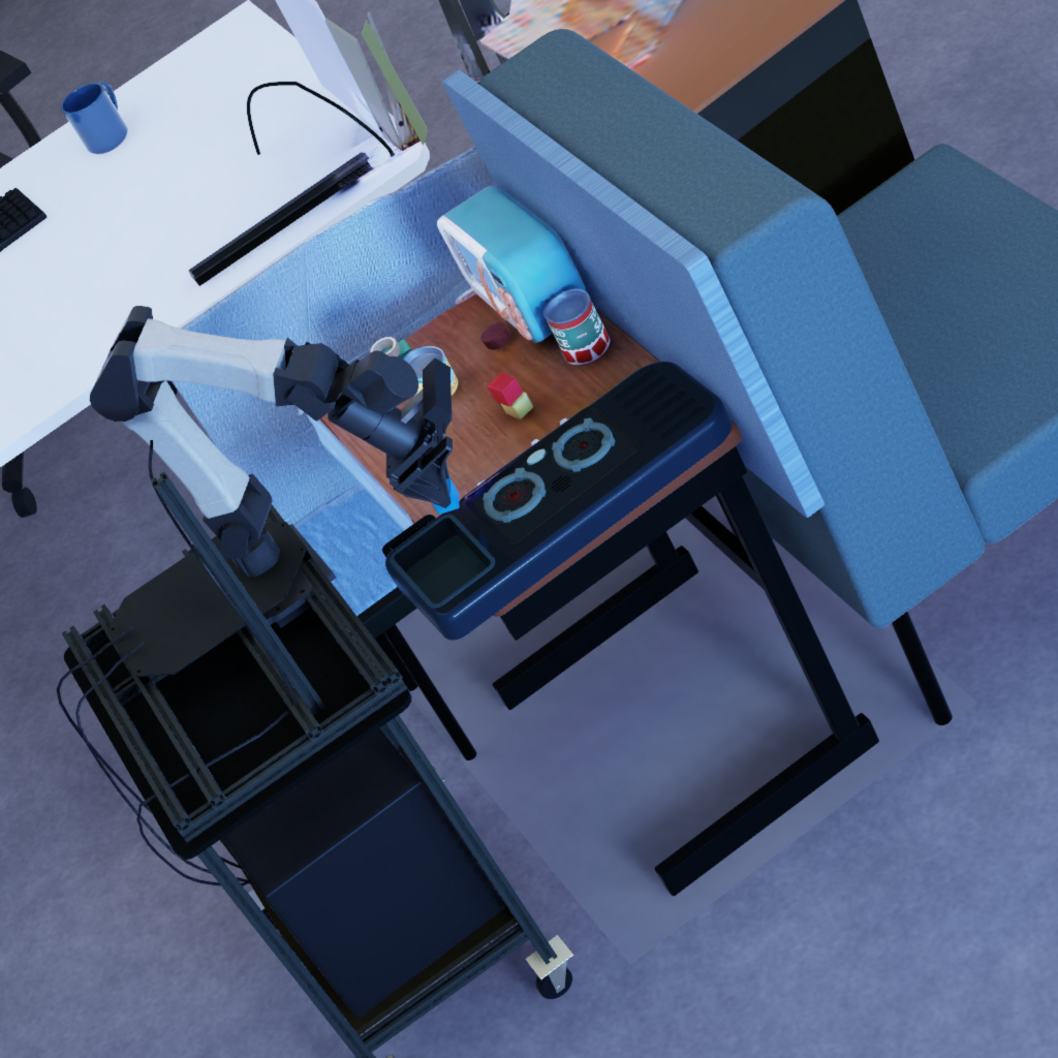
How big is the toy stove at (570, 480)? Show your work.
Actual span ≈ 47.5 cm
Edges: (410, 601), (702, 383)
Apparent span = √((702 − 410)² + (601 − 383)²) = 364 px
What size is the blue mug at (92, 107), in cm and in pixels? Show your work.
Actual span ≈ 11.9 cm
Edges: (79, 87), (116, 146)
Apparent span = √((116 − 79)² + (146 − 87)²) = 70 px
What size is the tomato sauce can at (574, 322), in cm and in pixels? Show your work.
Actual span ≈ 10.5 cm
Edges: (560, 292), (592, 361)
Apparent span = √((592 − 560)² + (361 − 292)²) = 76 px
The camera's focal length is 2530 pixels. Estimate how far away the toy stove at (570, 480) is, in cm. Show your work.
Depth = focal length × actual span ÷ apparent span = 2530 × 47.5 ÷ 364 = 330.2 cm
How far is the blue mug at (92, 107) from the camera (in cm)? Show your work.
Depth = focal length × actual span ÷ apparent span = 2530 × 11.9 ÷ 70 = 430.1 cm
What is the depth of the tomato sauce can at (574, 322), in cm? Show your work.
Depth = focal length × actual span ÷ apparent span = 2530 × 10.5 ÷ 76 = 349.5 cm
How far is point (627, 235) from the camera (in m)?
3.163
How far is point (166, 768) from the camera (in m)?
3.287
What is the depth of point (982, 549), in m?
3.491
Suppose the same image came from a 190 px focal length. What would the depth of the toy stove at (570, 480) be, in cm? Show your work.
Depth = focal length × actual span ÷ apparent span = 190 × 47.5 ÷ 364 = 24.8 cm
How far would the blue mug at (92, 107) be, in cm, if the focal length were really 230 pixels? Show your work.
Depth = focal length × actual span ÷ apparent span = 230 × 11.9 ÷ 70 = 39.1 cm
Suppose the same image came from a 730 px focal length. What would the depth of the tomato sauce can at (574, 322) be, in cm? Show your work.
Depth = focal length × actual span ÷ apparent span = 730 × 10.5 ÷ 76 = 100.9 cm
